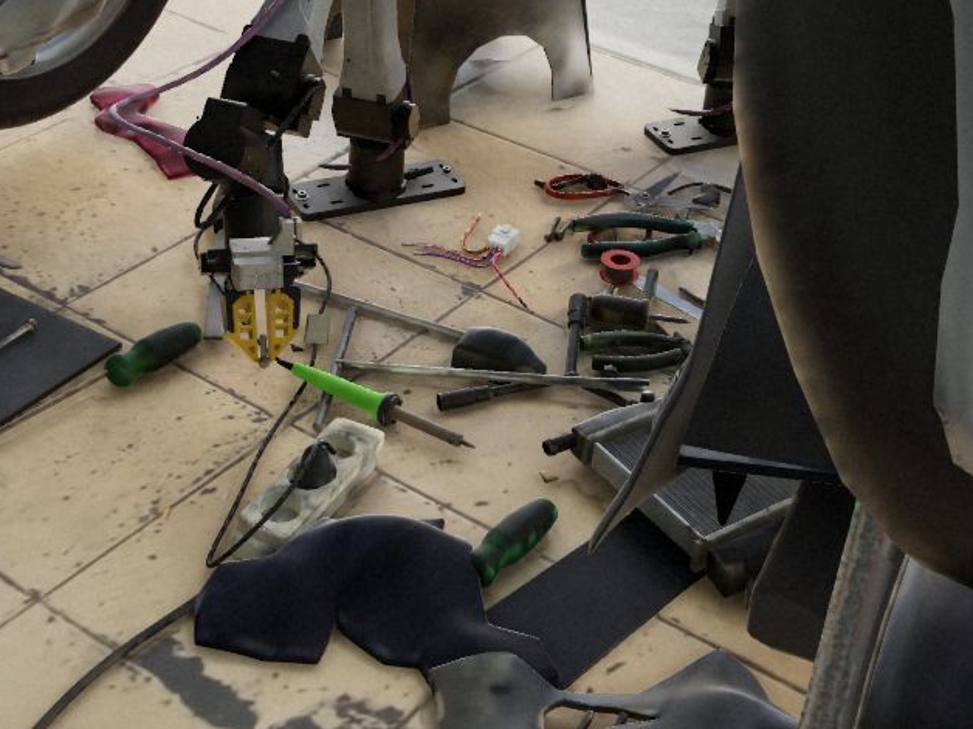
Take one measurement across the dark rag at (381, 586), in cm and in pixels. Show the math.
Physical span: about 12.0 cm
Edges: (375, 659), (389, 514)
Span in pixels = sqrt((389 - 375)^2 + (659 - 514)^2) = 146 px
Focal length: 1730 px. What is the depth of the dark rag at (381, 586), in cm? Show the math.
Distance = focal length * physical span / span in pixels = 1730 * 12.0 / 146 = 142.2 cm
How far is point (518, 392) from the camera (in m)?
1.618
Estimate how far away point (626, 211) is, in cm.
194.5
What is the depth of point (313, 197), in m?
1.915
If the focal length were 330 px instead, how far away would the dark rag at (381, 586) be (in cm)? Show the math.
Distance = focal length * physical span / span in pixels = 330 * 12.0 / 146 = 27.1 cm
